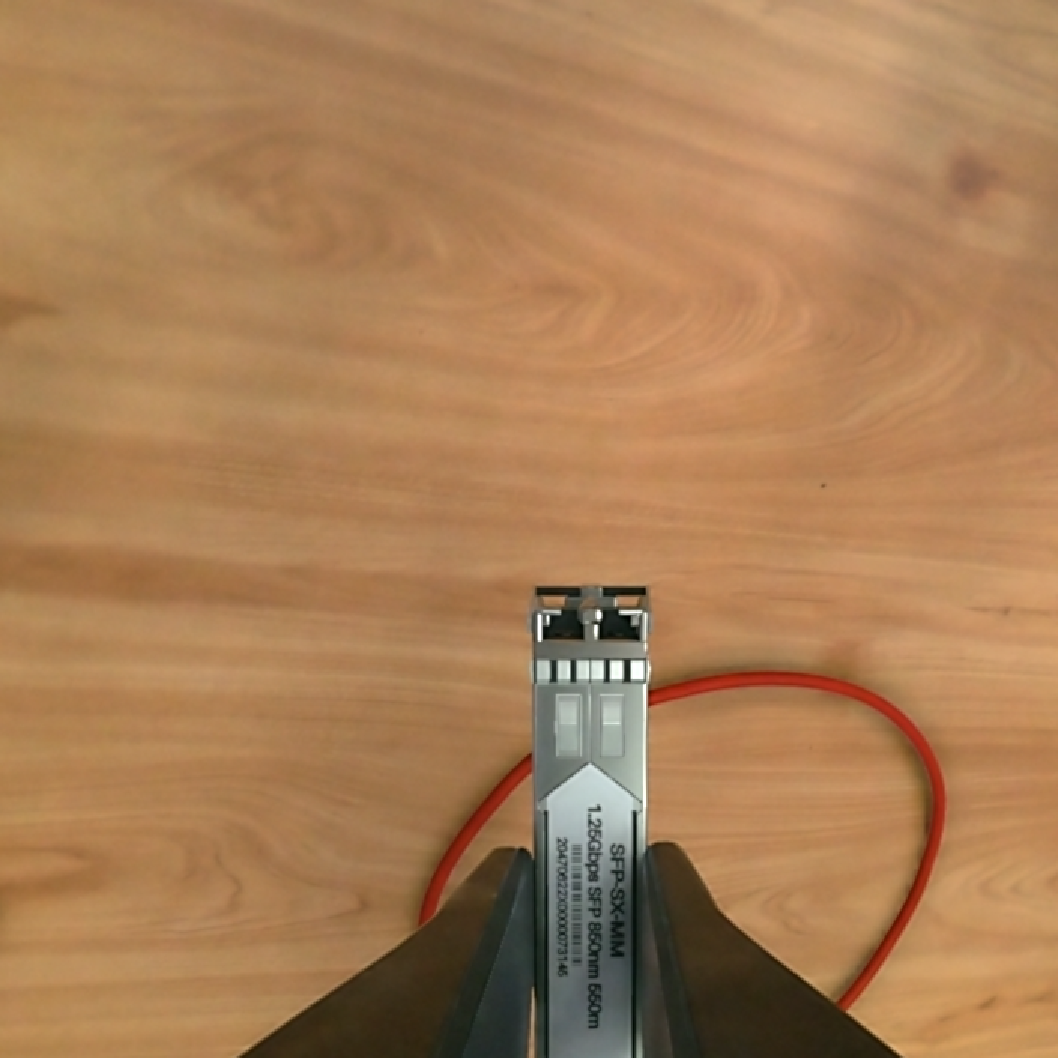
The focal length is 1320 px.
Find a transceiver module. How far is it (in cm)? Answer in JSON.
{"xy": [604, 998], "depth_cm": 15.4}
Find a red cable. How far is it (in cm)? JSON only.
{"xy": [938, 804], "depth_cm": 48.9}
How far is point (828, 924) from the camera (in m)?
0.51
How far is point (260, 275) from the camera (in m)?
0.32
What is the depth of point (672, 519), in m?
0.40
